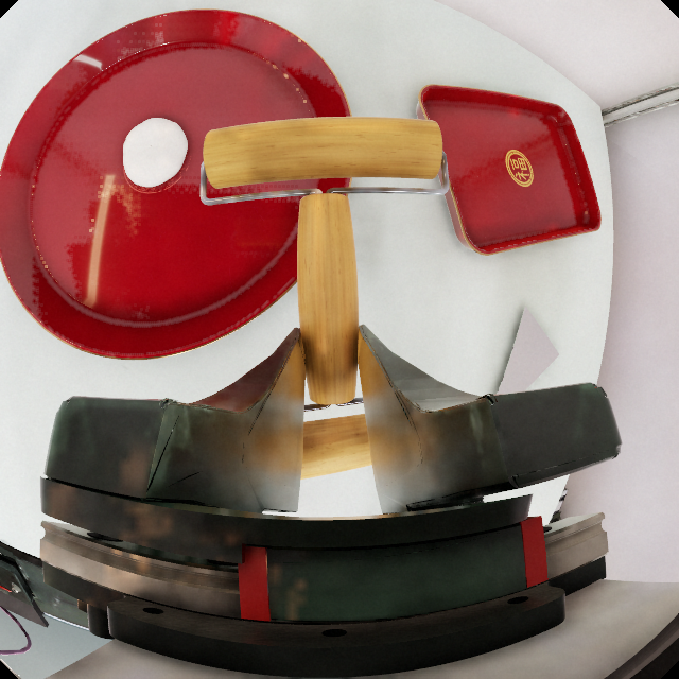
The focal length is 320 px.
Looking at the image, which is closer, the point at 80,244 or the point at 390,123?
the point at 390,123

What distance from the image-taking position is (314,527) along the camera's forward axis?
25mm

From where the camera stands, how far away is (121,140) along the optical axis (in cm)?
18.3

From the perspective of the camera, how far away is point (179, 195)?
0.668ft

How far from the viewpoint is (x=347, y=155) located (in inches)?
4.74

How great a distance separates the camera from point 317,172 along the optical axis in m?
0.13

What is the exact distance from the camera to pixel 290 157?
120mm

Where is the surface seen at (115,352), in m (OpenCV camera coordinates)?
(-0.152, 0.009, 0.182)

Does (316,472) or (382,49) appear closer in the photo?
(316,472)

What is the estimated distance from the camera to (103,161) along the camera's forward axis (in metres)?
0.18

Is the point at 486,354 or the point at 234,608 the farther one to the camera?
the point at 486,354

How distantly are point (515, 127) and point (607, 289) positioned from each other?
251mm

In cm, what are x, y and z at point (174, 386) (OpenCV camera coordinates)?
(-12.7, 3.6, 22.3)

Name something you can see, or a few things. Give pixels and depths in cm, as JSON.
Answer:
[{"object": "wooden double ended dough roller", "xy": [325, 240], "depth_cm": 12.7}, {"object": "red rectangular tray", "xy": [514, 180], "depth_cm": 27.1}, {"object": "metal scraper", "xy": [529, 336], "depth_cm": 29.0}, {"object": "white dough", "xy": [159, 139], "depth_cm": 18.3}]

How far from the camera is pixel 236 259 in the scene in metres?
0.22

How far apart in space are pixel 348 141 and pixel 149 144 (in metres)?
0.17

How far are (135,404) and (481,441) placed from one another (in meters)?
0.04

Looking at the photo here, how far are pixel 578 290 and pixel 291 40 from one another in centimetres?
40.3
